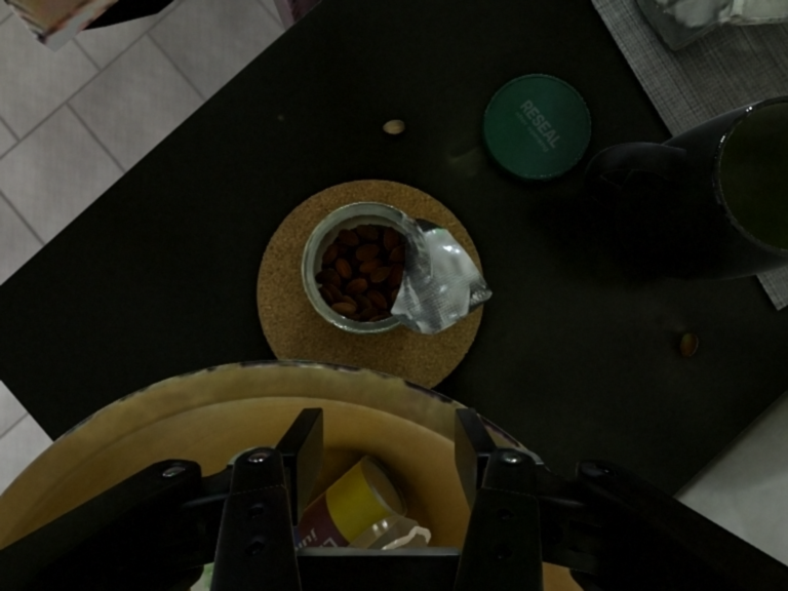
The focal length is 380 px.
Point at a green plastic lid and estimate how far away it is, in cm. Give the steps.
Location: (553, 124)
Endpoints: (497, 167), (575, 89)
Apparent span = √((575 - 497)² + (167 - 89)²) = 110 px
Real span ≈ 9.0 cm
Depth = focal length × real span / apparent span = 380 × 9.0 / 110 = 31.1 cm
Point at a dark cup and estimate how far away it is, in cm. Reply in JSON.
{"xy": [705, 181], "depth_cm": 20.6}
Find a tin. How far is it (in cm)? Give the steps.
Location: (365, 268)
Endpoints: (301, 268), (477, 268)
Apparent span = 477 - 301 = 176 px
Real span ≈ 11.3 cm
Depth = focal length × real span / apparent span = 380 × 11.3 / 176 = 24.4 cm
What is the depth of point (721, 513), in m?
0.27
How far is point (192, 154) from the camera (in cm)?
31.4
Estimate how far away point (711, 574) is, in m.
0.06
